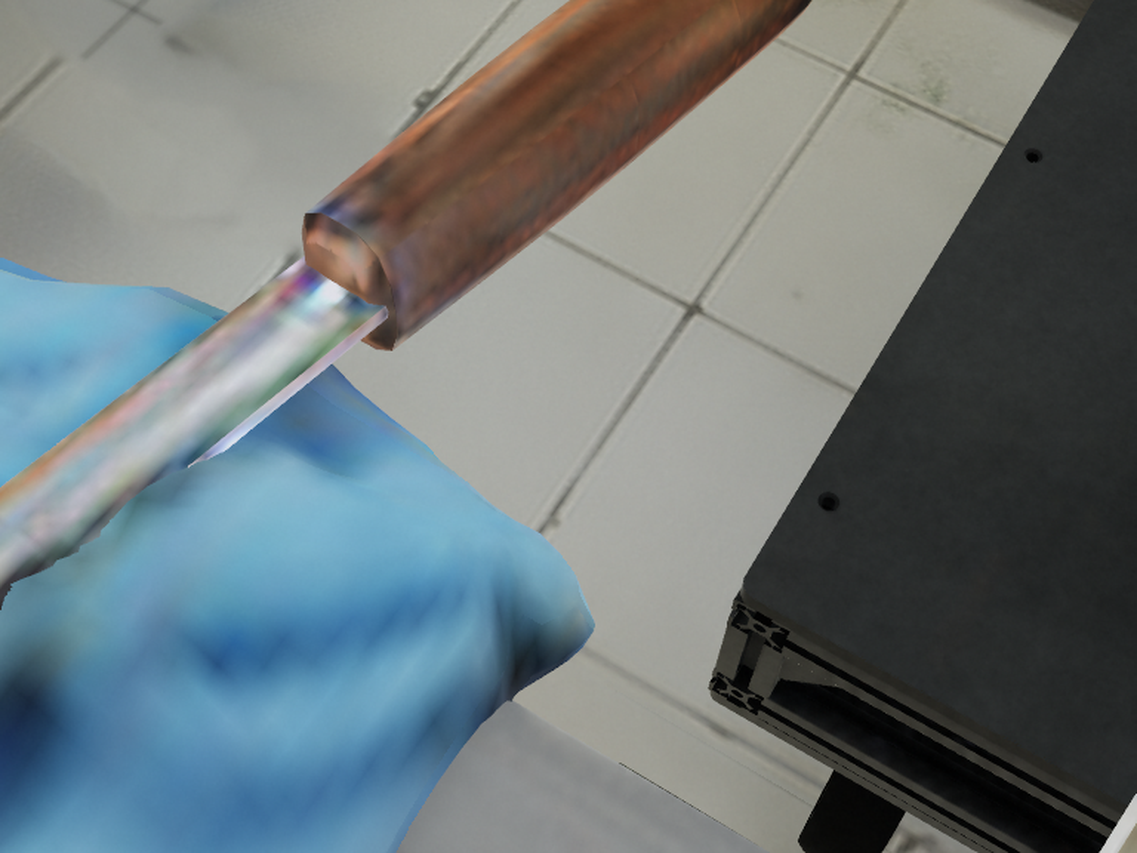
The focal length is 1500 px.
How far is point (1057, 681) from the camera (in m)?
0.634
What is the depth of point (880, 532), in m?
0.668
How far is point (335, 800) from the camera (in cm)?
20.5
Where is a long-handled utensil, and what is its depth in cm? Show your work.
Position in the image: (514, 132)
Opposite edges: (321, 199), (423, 325)
Apparent size = √((423 − 321)² + (325 − 199)²) = 162 px
Real size ≈ 2.7 cm
Depth = focal length × real size / apparent size = 1500 × 2.7 / 162 = 25.0 cm
